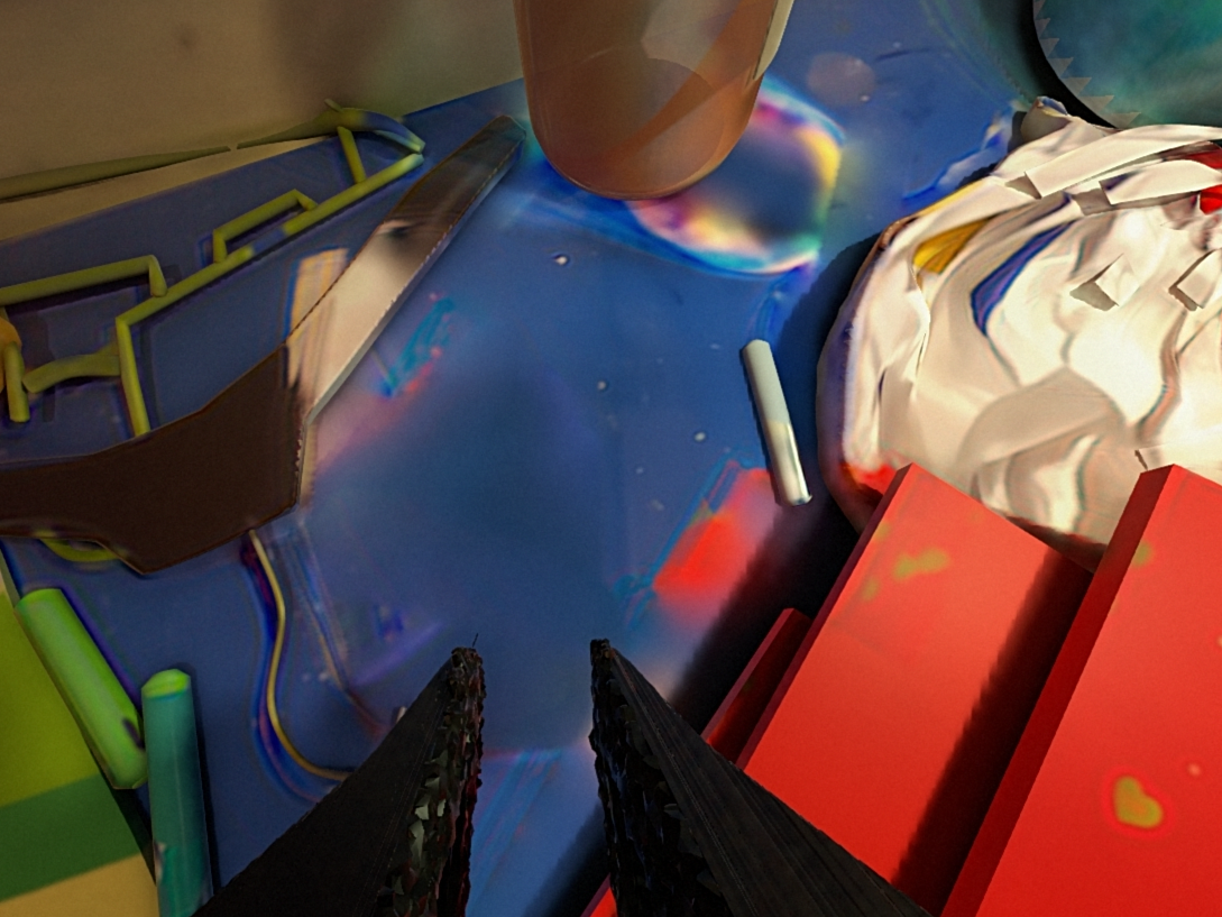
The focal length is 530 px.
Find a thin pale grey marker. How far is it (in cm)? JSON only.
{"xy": [775, 409], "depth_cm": 19.1}
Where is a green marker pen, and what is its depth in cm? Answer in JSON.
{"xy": [106, 706], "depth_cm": 17.9}
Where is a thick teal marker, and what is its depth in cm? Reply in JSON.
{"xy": [174, 855], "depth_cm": 16.2}
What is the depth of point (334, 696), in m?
0.183
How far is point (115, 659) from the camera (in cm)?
19.2
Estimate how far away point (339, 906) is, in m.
0.040
